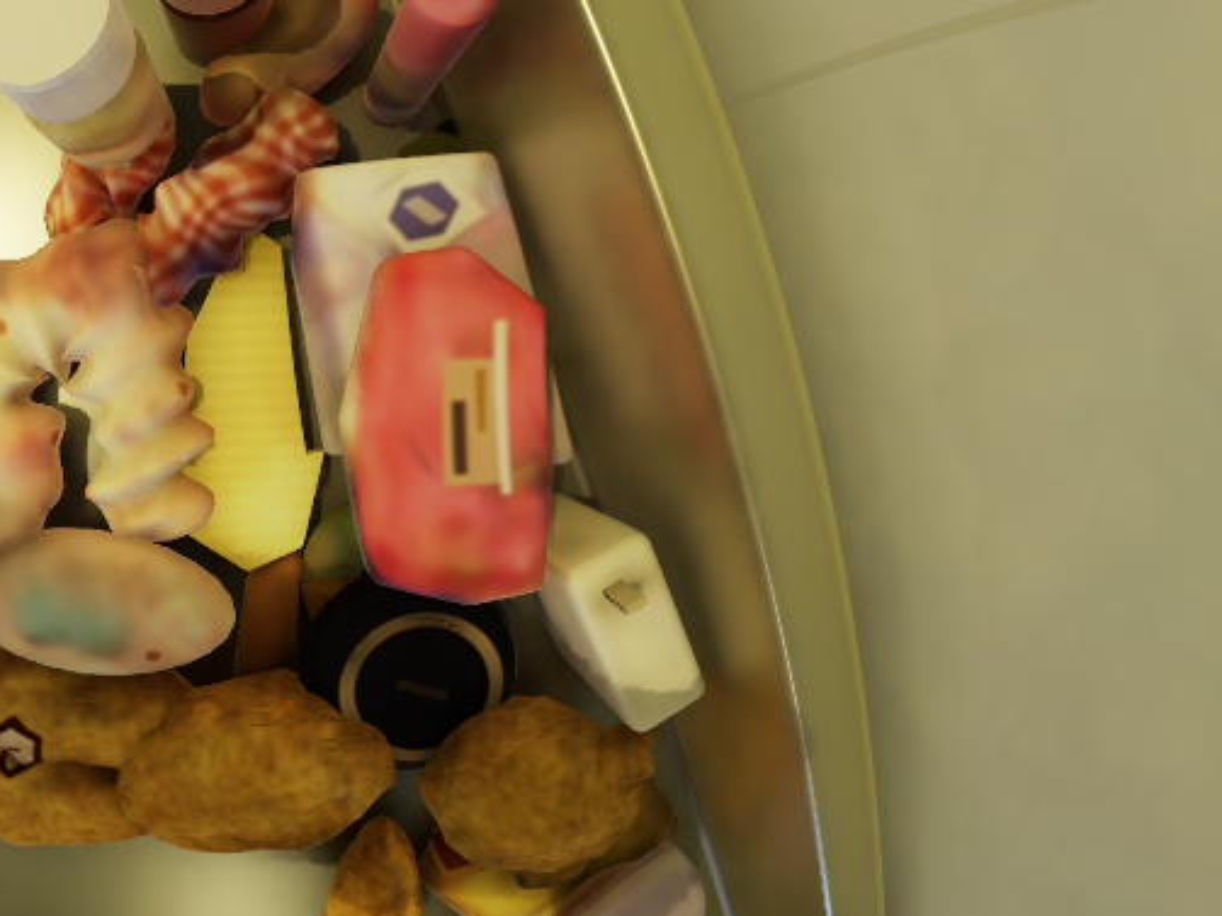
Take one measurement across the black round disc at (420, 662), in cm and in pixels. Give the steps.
True size: about 5.7 cm
Edges: (338, 590), (480, 714)
Size in the image = sqrt((480 - 338)^2 + (714 - 590)^2) = 189 px
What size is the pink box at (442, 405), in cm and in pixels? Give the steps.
True size: about 9.0 cm
Edges: (433, 248), (455, 602)
Size in the image = sqrt((455 - 433)^2 + (602 - 248)^2) = 355 px
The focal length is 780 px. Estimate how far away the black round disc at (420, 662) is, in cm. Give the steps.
Distance from the camera = focal length * true size / size in the image = 780 * 5.7 / 189 = 23.5 cm
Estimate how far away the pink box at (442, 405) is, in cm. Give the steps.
Distance from the camera = focal length * true size / size in the image = 780 * 9.0 / 355 = 19.8 cm
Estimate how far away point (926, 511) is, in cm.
14.5
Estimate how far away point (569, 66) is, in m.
0.13
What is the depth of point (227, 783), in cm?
20.1
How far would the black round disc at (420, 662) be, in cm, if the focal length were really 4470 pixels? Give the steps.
Distance from the camera = focal length * true size / size in the image = 4470 * 5.7 / 189 = 134.8 cm
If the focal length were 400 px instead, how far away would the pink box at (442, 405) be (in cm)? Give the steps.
Distance from the camera = focal length * true size / size in the image = 400 * 9.0 / 355 = 10.1 cm
